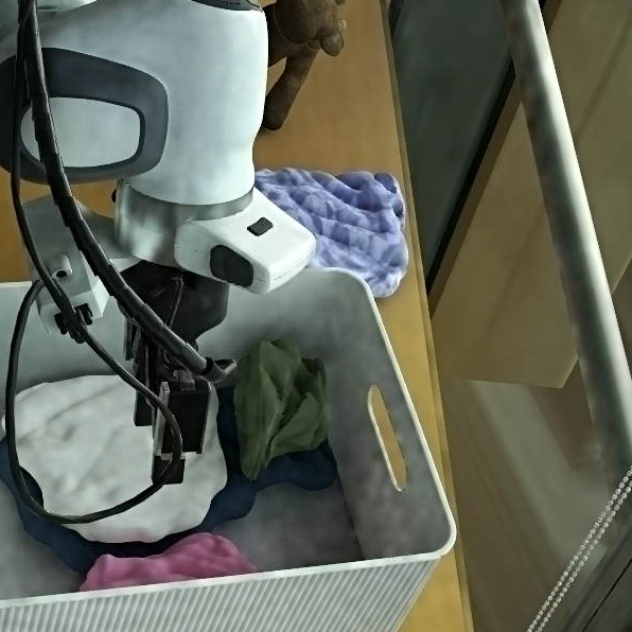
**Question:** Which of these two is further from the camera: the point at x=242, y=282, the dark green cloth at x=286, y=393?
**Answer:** The dark green cloth at x=286, y=393.

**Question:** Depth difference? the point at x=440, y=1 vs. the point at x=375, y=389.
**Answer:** 0.48m.

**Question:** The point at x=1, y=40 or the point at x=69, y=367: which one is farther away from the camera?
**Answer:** The point at x=69, y=367.

